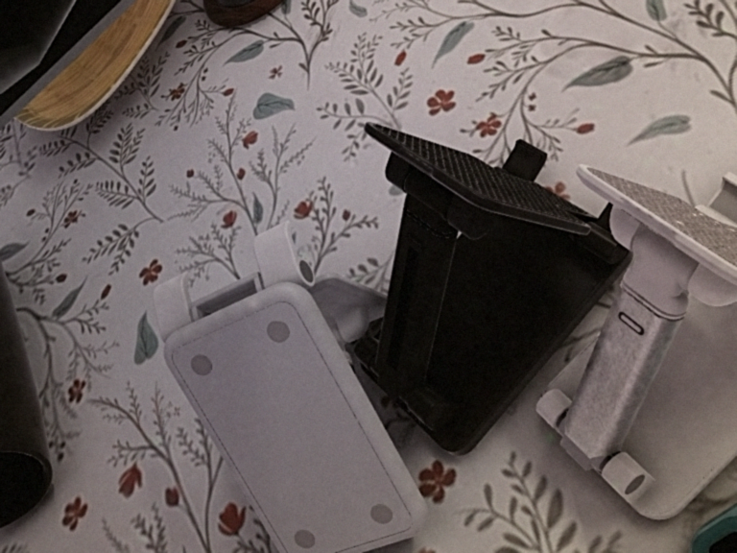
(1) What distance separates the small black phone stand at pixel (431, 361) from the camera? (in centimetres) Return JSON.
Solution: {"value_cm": 34.2}
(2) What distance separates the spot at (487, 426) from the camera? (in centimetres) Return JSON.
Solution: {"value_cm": 32.0}
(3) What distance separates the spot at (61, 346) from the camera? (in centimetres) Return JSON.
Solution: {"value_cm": 49.1}
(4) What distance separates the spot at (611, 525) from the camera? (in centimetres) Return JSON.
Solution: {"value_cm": 28.4}
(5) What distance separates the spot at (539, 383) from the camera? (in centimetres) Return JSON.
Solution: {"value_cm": 32.2}
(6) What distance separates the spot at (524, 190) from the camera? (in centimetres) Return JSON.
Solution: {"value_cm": 30.5}
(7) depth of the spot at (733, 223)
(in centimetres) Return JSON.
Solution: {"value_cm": 29.0}
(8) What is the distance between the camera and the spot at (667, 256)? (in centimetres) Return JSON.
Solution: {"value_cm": 23.0}
